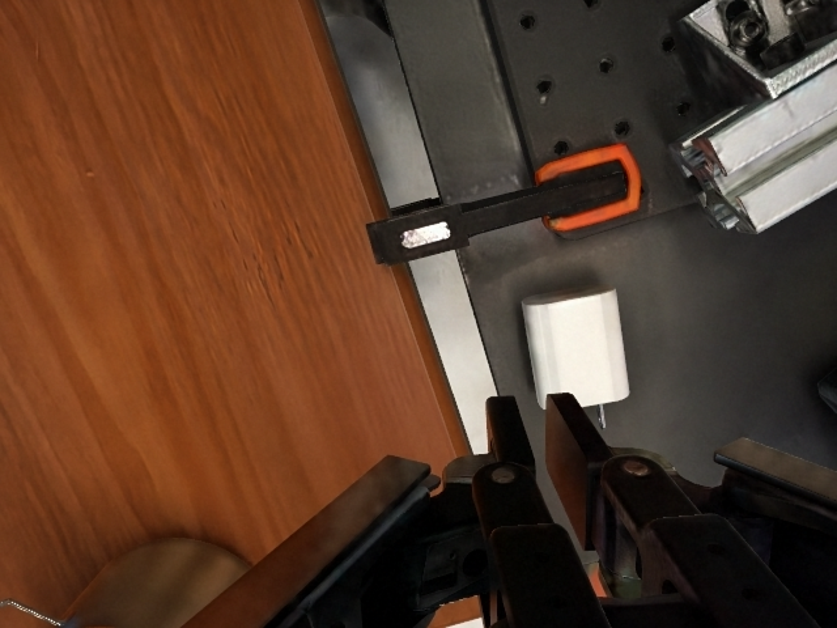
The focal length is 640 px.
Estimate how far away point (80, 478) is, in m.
0.28
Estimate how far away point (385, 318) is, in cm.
26.7
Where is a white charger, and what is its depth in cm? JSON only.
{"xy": [580, 332], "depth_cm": 26.2}
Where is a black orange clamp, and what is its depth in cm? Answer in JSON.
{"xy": [602, 186], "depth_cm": 24.3}
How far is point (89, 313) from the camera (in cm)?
26.9
